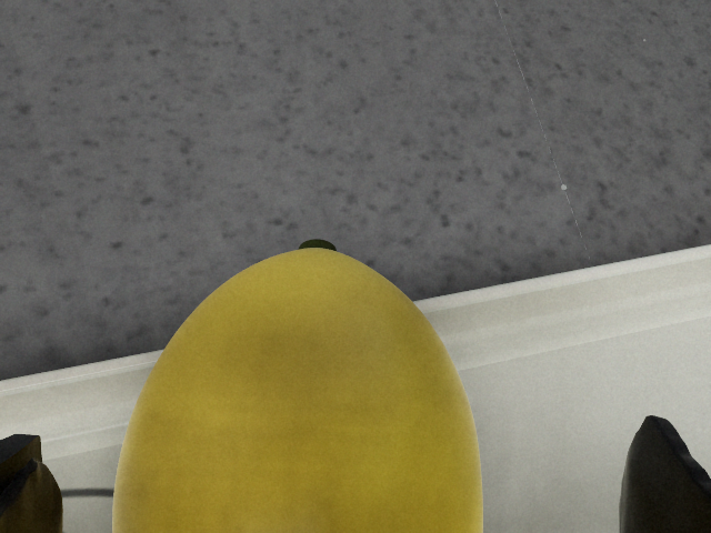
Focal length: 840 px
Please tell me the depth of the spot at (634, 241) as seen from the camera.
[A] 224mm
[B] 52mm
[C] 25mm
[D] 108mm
A
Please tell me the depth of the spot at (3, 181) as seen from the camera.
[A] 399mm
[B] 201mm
B
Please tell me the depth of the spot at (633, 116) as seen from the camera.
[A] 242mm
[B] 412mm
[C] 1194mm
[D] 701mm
A
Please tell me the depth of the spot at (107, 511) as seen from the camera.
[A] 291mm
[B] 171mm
B
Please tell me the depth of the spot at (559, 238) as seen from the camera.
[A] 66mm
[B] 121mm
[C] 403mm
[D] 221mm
D
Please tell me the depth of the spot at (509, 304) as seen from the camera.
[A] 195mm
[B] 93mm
A
